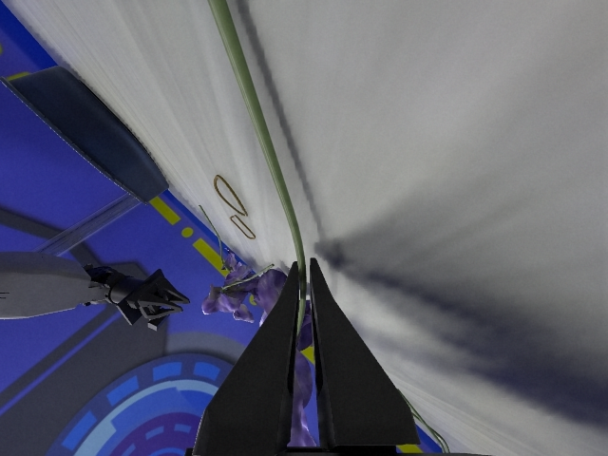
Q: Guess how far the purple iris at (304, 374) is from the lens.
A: Approximately 0.213 metres.
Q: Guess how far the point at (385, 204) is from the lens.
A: Approximately 0.058 metres.
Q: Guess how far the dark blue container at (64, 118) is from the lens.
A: Approximately 0.255 metres.
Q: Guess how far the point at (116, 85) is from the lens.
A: Approximately 0.170 metres.
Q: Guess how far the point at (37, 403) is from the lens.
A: Approximately 0.462 metres.
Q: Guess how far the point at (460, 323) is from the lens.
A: Approximately 0.074 metres.
